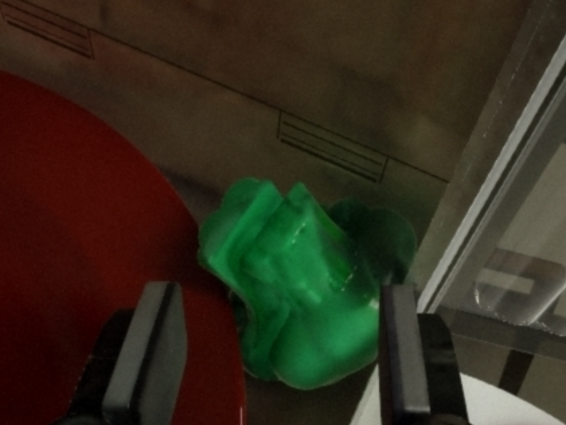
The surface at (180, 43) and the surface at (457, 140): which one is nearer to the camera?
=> The closer one is the surface at (457, 140).
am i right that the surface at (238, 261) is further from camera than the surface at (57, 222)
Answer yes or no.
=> No.
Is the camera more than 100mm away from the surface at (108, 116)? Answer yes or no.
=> Yes.
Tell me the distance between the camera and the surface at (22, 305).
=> 227mm from the camera.
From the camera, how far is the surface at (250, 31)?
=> 198mm or so.
